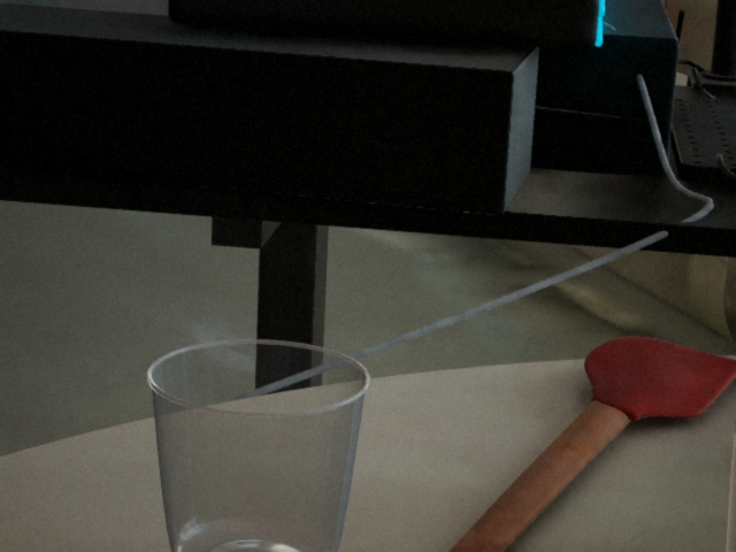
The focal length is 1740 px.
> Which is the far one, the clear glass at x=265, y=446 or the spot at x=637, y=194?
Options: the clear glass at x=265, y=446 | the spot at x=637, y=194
the spot at x=637, y=194
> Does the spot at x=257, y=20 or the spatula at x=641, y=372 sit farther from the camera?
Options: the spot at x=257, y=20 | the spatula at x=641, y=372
the spot at x=257, y=20
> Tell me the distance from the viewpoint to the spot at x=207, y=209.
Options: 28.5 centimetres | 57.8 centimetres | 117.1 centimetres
117.1 centimetres
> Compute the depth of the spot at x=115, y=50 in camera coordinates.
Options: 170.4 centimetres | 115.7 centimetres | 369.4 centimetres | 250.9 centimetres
115.7 centimetres
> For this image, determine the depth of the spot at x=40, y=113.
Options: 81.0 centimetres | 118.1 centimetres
118.1 centimetres
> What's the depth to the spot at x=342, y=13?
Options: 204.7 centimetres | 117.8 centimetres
117.8 centimetres
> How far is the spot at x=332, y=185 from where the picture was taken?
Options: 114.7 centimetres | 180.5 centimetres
114.7 centimetres
